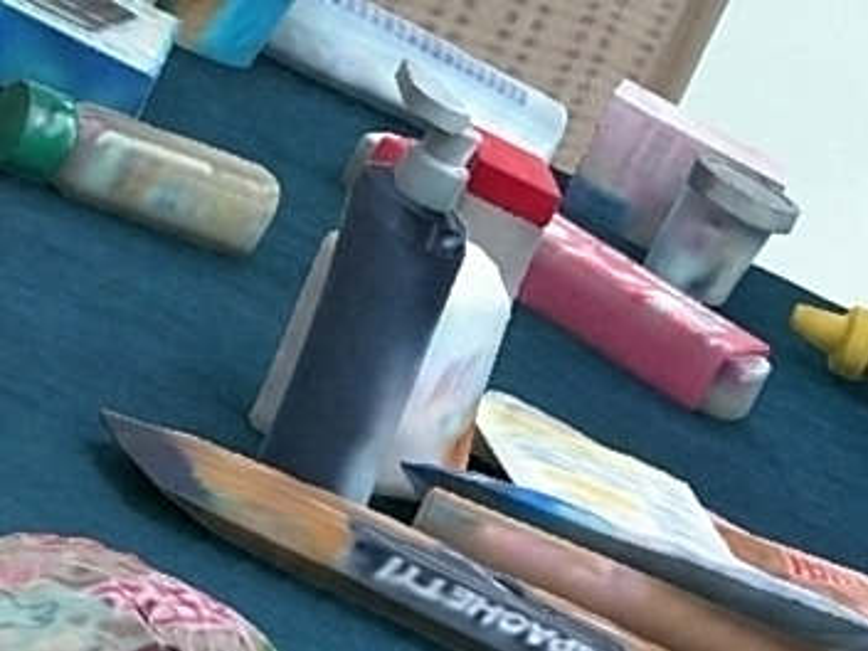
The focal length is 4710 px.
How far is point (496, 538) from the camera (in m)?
1.613
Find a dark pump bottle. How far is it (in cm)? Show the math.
Position in the image: (331, 417)
Edge pixels: (330, 263), (446, 302)
Apparent span = sqrt((446 - 330)**2 + (302 - 263)**2) = 122 px
Real span ~ 4.1 cm
Distance = focal length * real span / apparent span = 4710 * 4.1 / 122 = 158.3 cm
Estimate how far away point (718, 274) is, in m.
2.264
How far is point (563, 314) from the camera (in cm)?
206.3
